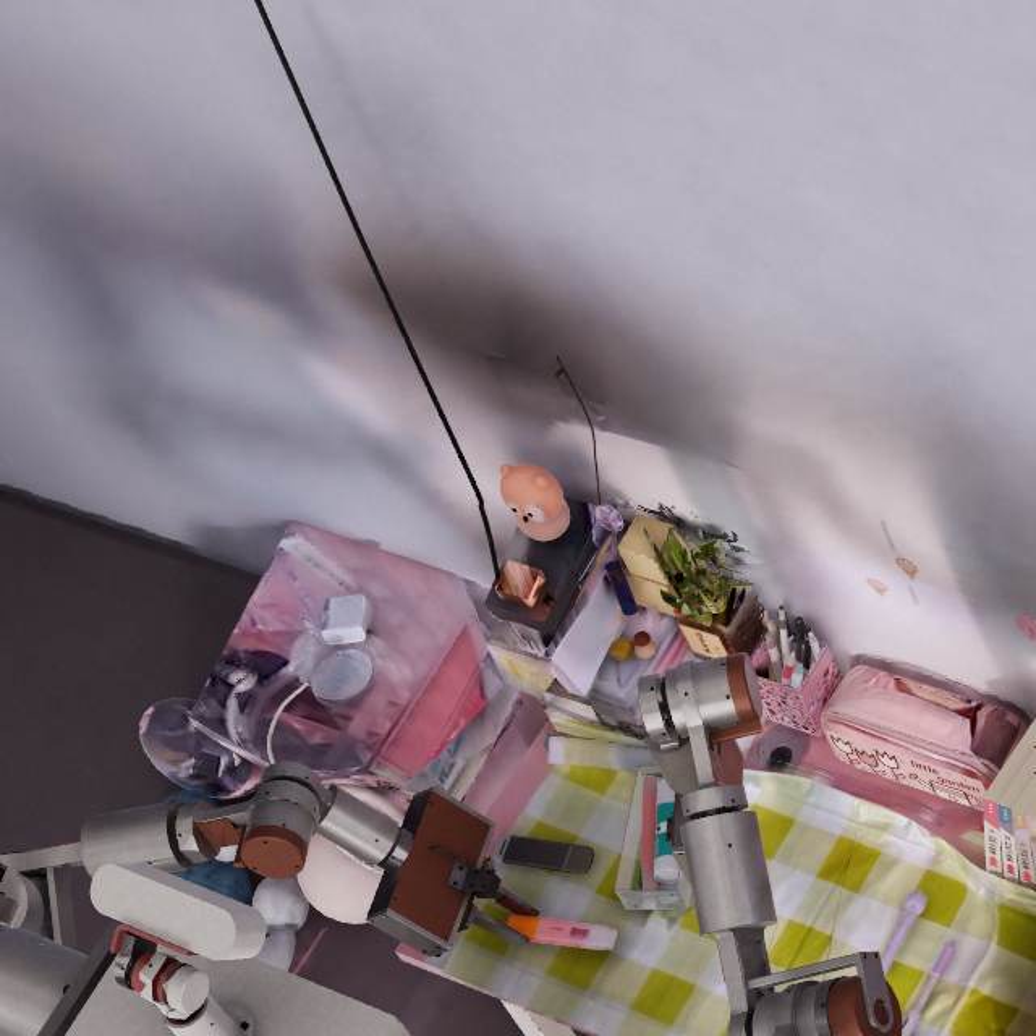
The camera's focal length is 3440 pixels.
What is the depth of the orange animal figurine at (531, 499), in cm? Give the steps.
Physical span ≈ 5.6 cm
Edge pixels: (511, 510), (559, 486)
Apparent span = sqrt((559 - 511)^2 + (510 - 486)^2) = 54 px
Distance from the camera = focal length * physical span / apparent span = 3440 * 5.6 / 54 = 356.7 cm
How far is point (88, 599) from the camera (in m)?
4.330
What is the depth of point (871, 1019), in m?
3.046
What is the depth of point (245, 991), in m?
2.941
